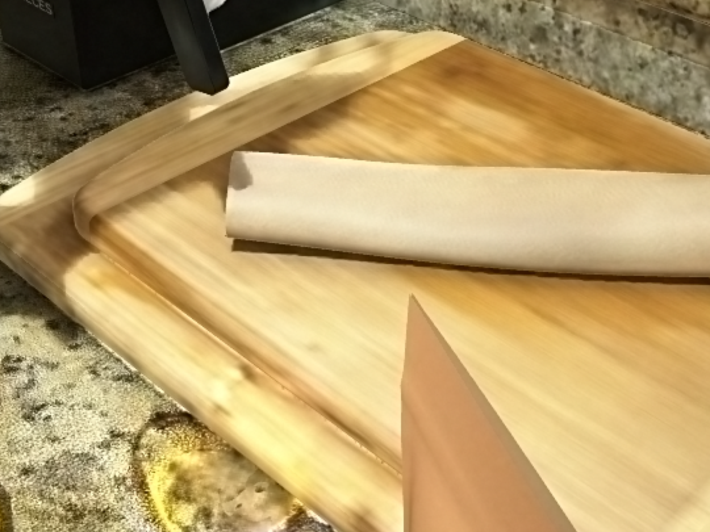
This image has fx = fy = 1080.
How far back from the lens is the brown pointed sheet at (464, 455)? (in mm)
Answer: The brown pointed sheet at (464, 455) sits about 200 millimetres away.
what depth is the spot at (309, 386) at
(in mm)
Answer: It's roughly 418 millimetres from the lens.
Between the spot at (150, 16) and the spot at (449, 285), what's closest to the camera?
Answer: The nearer one is the spot at (449, 285).
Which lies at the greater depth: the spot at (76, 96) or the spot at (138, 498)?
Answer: Farther: the spot at (76, 96)
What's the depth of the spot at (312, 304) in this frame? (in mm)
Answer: Roughly 452 millimetres from the viewpoint.
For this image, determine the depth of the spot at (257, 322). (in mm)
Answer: That's 441 millimetres.
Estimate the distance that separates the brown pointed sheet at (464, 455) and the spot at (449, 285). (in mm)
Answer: roughly 267 millimetres
